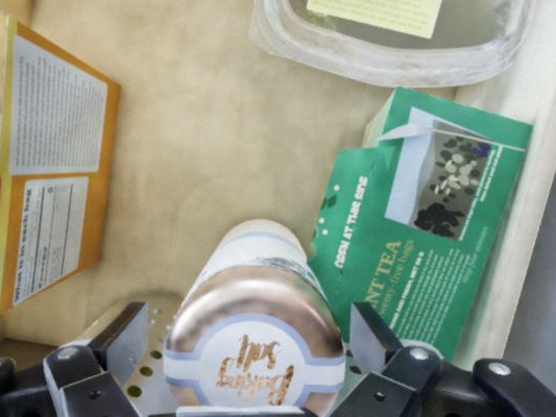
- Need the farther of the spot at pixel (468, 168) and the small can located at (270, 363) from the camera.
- the spot at pixel (468, 168)
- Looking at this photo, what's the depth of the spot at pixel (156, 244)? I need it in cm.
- roughly 24.7 centimetres
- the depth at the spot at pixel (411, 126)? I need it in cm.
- roughly 15.3 centimetres
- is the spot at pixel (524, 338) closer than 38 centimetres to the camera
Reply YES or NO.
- YES
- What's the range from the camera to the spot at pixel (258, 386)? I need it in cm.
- roughly 11.3 centimetres
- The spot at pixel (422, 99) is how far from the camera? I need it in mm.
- roughly 156 millimetres
